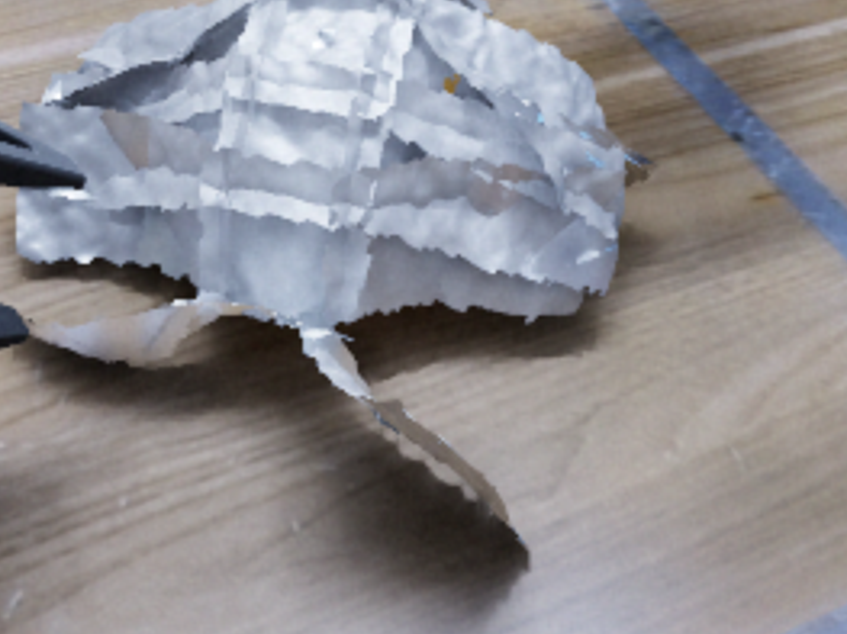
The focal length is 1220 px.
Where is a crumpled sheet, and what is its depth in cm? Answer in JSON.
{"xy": [198, 165], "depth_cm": 39.3}
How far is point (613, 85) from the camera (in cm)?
52.3
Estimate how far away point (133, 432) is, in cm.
38.7
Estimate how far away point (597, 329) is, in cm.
42.5
